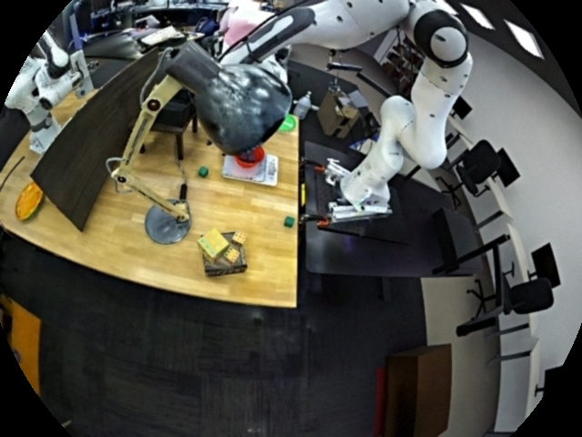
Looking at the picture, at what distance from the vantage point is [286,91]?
266 millimetres

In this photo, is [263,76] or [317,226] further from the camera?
[317,226]

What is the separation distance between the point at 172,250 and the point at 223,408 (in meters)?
1.032

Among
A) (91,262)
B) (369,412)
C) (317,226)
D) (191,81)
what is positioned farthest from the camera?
(369,412)

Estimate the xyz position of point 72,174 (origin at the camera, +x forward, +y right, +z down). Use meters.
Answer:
(0.351, -0.596, -0.120)

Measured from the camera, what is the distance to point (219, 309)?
3.679 ft

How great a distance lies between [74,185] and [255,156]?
23.92 inches

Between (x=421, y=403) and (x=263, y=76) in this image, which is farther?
(x=421, y=403)

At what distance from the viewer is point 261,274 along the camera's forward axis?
590 mm

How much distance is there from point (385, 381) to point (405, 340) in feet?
1.289

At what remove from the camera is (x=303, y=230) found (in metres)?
0.751

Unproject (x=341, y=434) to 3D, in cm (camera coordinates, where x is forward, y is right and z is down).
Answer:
(88.6, 34.4, 147.4)

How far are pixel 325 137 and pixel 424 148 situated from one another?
76.13 inches

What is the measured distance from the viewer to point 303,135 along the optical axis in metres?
2.129

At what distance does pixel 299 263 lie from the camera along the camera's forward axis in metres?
1.434

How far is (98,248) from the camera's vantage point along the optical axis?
0.443 metres

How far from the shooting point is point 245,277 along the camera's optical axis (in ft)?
1.874
